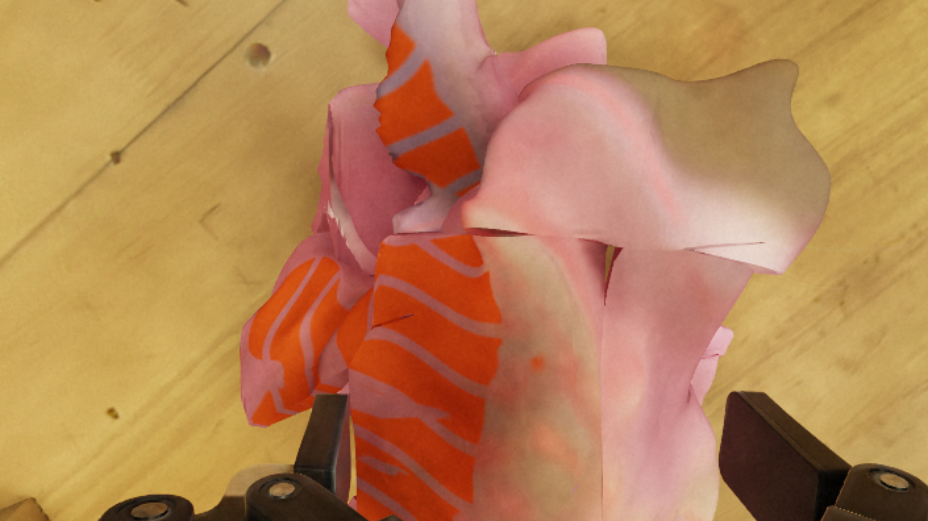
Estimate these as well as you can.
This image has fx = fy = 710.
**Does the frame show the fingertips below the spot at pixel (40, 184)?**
yes

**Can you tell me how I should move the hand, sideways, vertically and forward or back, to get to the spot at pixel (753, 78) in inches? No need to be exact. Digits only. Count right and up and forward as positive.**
+3, +3, +2

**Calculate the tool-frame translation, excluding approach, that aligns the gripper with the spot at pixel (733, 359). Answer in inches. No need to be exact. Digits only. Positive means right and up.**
+5, -2

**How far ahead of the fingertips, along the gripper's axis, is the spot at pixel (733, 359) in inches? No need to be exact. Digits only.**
5

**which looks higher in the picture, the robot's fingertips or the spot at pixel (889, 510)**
the robot's fingertips

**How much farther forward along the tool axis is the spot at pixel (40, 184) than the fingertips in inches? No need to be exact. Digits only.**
5

